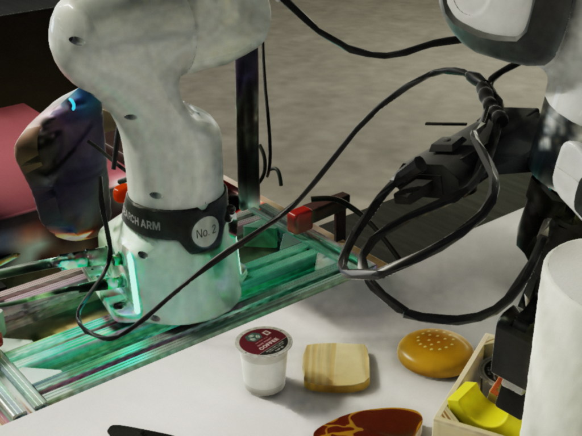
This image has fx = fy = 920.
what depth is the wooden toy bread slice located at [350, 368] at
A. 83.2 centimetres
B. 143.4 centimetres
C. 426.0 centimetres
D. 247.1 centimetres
A
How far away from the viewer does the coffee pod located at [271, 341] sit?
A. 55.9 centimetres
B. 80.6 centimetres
B
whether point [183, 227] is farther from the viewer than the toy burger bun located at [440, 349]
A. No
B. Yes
B
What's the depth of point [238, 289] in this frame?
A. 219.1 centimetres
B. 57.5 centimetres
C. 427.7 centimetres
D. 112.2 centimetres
D
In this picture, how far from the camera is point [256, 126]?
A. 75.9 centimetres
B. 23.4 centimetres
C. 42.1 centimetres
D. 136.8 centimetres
D
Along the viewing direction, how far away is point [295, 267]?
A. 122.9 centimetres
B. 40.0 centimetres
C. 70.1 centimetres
A
